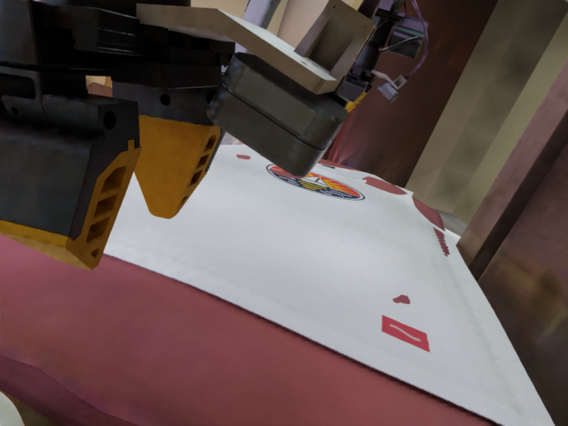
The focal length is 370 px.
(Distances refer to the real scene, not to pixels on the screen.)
distance from the point at [357, 339] to the point at [218, 116] is roughly 19 cm
The depth of the point at [339, 76] is 14 cm.
From the point at [359, 270] to the point at [381, 368] it is 13 cm.
Relative to the camera, the point at [393, 21] sits at a depth of 75 cm.
Between the point at [381, 368] and the point at [218, 116], the more distant from the lens is the point at [381, 368].
The camera's distance to the point at [3, 203] comes out to 13 cm.
Comparing the point at [357, 339] with the point at [359, 270], the object at greater depth is the point at [359, 270].
